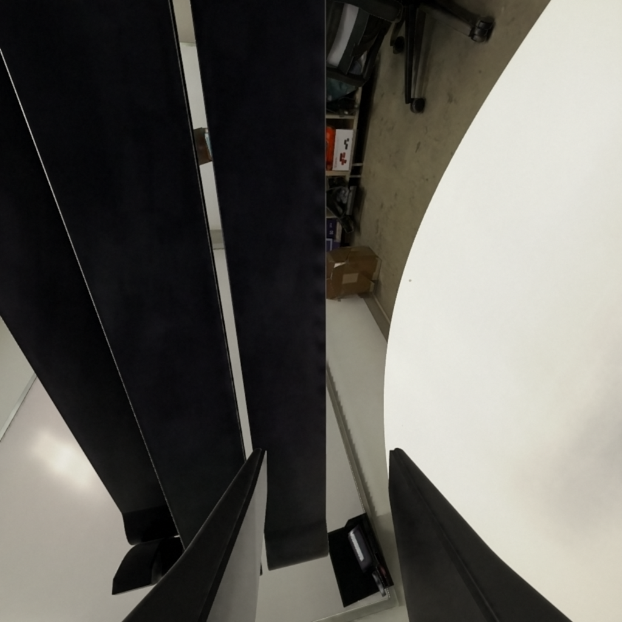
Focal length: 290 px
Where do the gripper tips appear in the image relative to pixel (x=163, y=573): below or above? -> Above
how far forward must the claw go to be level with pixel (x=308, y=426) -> Approx. 22 mm
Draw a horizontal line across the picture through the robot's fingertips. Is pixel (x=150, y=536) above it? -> No
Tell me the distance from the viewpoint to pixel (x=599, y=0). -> Approx. 146 mm
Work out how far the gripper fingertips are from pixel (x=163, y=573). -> Approx. 89 mm
